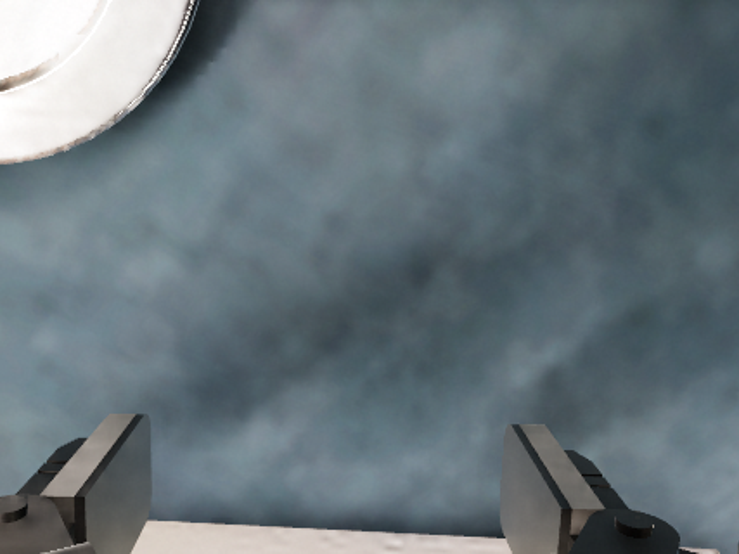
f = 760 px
Prompt: Range to the point at column 343, row 525? In inches, please. Digits only.
Response: 7.0

Prompt: I want to know how far the point at column 343, row 525 is from the point at column 26, row 276. In inches, please. Digits only.
Response: 3.5

Prompt: How much distance lies between the point at column 416, row 438 and the point at column 102, row 78, point to point? In inches, please. Digits only.
Response: 3.8

Prompt: I want to know how far the point at column 360, row 89 is from the camera. In inches, please. Digits only.
Response: 5.1

Prompt: Give the depth of the point at column 416, row 438 relative to the camera. In inches, please. Digits only.
Response: 6.5

Prompt: Say the depth of the point at column 212, row 40. In inches, please. Digits only.
Response: 4.9

Prompt: In this picture, how far from the camera is the point at column 345, row 423? In inches, please. Digits only.
Response: 6.5

Prompt: Figure out whether the point at column 26, row 276 or the point at column 102, row 78 is nearer the camera.
Response: point at column 102, row 78

